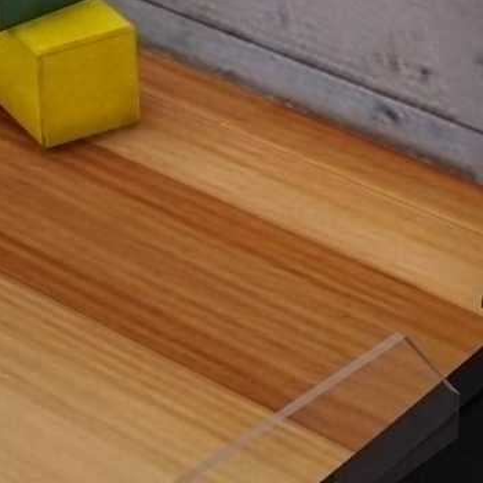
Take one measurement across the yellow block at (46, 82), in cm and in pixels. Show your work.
Physical span: about 3.4 cm
Opposite edges: (40, 16), (52, 146)
Span in pixels = sqrt((52 - 40)^2 + (146 - 16)^2) = 131 px
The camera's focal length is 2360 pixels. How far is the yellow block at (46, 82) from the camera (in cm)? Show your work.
Distance = focal length * physical span / span in pixels = 2360 * 3.4 / 131 = 61.3 cm
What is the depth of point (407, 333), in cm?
53.9
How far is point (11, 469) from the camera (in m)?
0.501
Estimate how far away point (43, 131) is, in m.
0.613
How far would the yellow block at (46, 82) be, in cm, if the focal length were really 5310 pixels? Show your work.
Distance = focal length * physical span / span in pixels = 5310 * 3.4 / 131 = 137.8 cm
